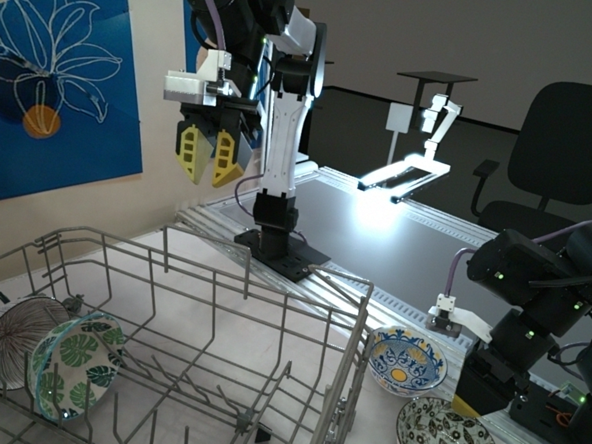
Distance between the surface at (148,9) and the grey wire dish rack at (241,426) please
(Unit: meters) Roughly 0.775m.
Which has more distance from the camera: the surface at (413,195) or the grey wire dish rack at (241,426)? The surface at (413,195).
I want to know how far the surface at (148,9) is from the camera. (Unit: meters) Roughly 0.791m.
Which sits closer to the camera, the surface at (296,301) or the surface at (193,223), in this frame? The surface at (296,301).
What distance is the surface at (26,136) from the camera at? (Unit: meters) Roughly 0.717m.
